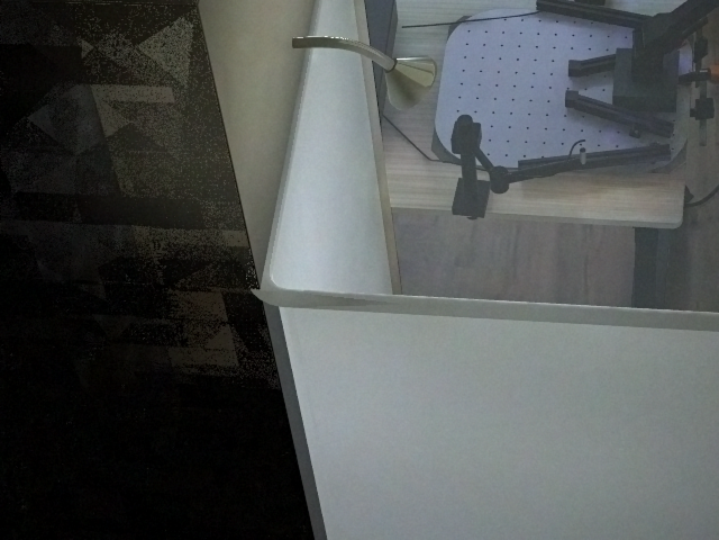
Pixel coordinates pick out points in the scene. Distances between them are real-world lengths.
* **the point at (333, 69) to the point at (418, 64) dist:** 1.1 feet
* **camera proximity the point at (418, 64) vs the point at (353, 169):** the point at (418, 64)
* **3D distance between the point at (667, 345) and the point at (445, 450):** 1.6 feet
